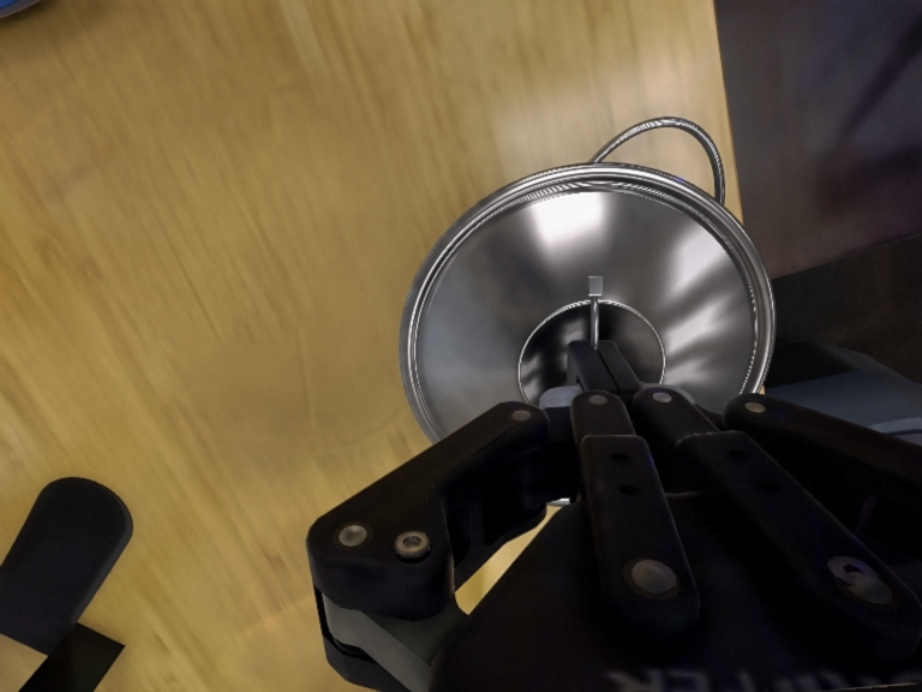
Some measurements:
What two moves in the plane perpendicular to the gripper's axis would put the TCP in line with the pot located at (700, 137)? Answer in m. right by 0.038 m and up by 0.067 m
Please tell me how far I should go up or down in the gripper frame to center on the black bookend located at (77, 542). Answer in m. down by 0.146 m
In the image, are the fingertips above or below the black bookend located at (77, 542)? above
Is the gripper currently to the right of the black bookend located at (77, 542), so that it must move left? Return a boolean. true
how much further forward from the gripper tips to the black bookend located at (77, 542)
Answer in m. 0.081 m
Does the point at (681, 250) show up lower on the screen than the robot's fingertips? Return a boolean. false
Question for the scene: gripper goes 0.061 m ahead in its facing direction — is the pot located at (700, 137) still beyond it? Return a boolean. false
